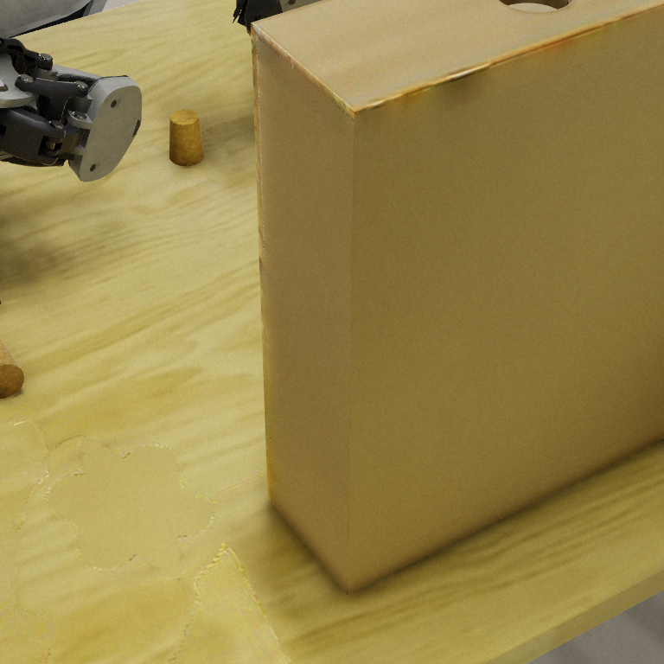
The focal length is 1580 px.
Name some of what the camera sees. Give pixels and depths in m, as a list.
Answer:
- brown cork (187, 140): 0.986 m

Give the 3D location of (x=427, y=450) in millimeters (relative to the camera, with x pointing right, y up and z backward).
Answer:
(43, -53, -707)

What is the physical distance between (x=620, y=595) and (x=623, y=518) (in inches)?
1.84

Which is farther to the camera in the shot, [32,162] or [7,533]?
[32,162]

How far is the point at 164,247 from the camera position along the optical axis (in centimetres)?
93.6

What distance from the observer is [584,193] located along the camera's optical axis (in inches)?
26.09

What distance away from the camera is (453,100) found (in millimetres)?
587

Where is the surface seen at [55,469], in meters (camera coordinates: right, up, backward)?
(-0.140, -0.070, -0.799)

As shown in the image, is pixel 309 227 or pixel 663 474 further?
pixel 663 474

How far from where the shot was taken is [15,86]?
2.743 ft

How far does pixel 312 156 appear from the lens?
60.4 cm

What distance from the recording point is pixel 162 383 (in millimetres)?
847

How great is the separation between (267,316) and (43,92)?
219 millimetres

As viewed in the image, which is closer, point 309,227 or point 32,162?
point 309,227

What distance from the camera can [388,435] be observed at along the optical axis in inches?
26.95

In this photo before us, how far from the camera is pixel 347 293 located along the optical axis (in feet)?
2.037

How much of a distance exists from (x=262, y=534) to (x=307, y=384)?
11.1 cm

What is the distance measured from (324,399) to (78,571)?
0.161 metres
